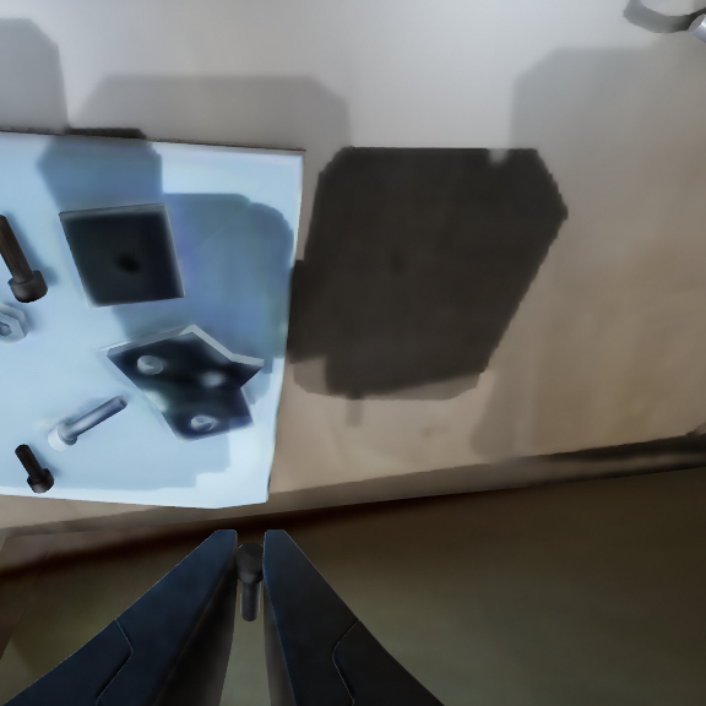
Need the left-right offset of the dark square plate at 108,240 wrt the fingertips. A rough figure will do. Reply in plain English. Best guess: 3 cm left.
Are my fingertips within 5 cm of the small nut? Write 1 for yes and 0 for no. 0
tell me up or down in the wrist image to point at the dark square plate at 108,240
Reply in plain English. Up, as the camera sees it.
